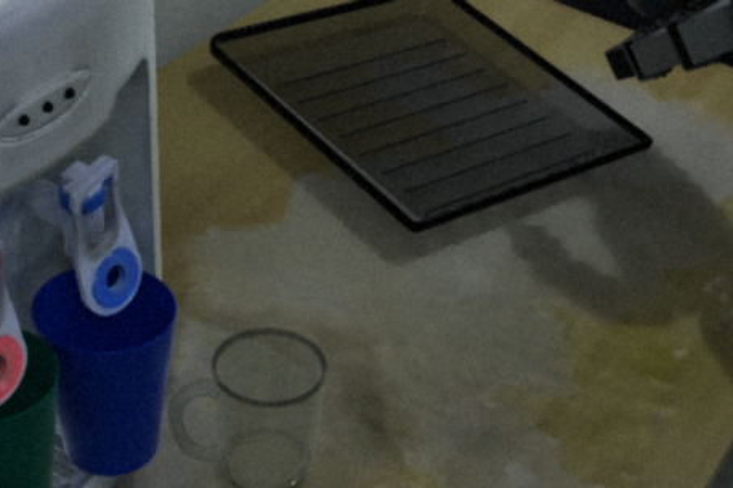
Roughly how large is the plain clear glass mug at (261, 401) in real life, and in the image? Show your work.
True span ≈ 9.5 cm
Opposite edges: (221, 463), (304, 337)
Span in the image = √((304 - 221)² + (463 - 337)²) = 151 px
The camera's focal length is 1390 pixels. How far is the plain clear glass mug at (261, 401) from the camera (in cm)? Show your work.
Distance = focal length · true span / span in the image = 1390 · 9.5 / 151 = 87.5 cm
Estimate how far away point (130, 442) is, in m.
0.828
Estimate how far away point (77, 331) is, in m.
0.838
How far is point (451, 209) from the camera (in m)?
1.094
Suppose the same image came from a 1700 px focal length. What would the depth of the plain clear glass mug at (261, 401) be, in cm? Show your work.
Distance = focal length · true span / span in the image = 1700 · 9.5 / 151 = 107.0 cm
